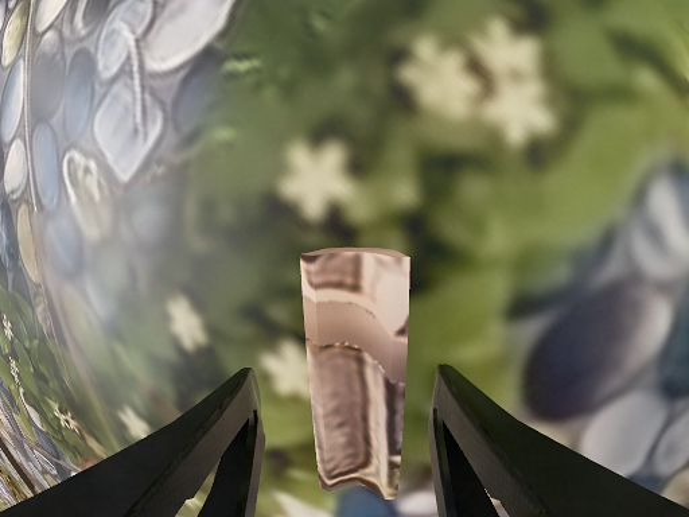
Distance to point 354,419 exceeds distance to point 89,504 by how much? Point 354,419 is farther by 8.0 centimeters.
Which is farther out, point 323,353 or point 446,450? Point 323,353 is the more distant one.
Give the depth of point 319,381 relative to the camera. Roughly 10.5 centimeters.
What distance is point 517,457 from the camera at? About 4.7 centimeters from the camera.
